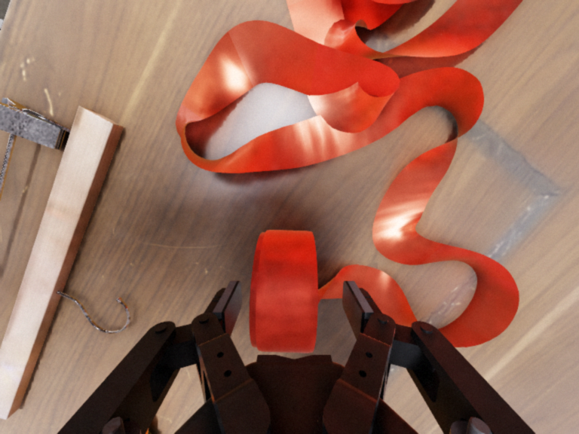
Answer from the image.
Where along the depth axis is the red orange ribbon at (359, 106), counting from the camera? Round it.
15 centimetres
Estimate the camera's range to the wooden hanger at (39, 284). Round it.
19 centimetres
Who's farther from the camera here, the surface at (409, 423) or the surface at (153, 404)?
the surface at (409, 423)
